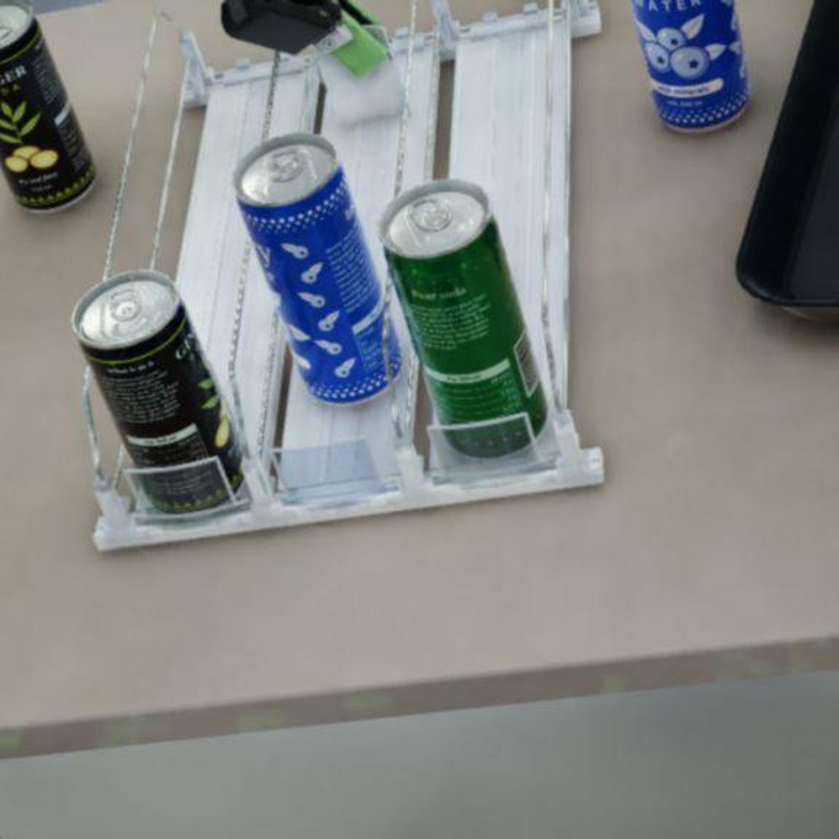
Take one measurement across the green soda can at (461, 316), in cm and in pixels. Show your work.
True size ~ 5.1 cm
Edges: (409, 332), (518, 300)
Size in pixels = sqrt((518 - 409)**2 + (332 - 300)**2) = 114 px
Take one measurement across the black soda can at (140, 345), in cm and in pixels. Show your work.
True size ~ 9.4 cm
Edges: (113, 276), (187, 463)
Size in pixels = sqrt((187 - 113)**2 + (463 - 276)**2) = 201 px
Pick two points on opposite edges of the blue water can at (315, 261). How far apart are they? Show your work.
True size ~ 13.9 cm
Edges: (274, 137), (362, 403)
Size in pixels = sqrt((362 - 274)**2 + (403 - 137)**2) = 280 px
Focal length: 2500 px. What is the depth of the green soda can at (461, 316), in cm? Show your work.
Depth = focal length * true size / size in pixels = 2500 * 5.1 / 114 = 111.8 cm
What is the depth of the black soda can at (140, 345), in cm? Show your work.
Depth = focal length * true size / size in pixels = 2500 * 9.4 / 201 = 116.9 cm
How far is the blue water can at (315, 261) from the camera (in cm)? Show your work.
Depth = focal length * true size / size in pixels = 2500 * 13.9 / 280 = 124.1 cm
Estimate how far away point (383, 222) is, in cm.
111.6
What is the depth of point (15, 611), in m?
1.206
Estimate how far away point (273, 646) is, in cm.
114.2
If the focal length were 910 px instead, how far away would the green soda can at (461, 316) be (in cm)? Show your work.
Depth = focal length * true size / size in pixels = 910 * 5.1 / 114 = 40.7 cm
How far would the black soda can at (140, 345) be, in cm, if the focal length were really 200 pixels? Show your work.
Depth = focal length * true size / size in pixels = 200 * 9.4 / 201 = 9.4 cm
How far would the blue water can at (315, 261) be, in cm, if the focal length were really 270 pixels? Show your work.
Depth = focal length * true size / size in pixels = 270 * 13.9 / 280 = 13.4 cm
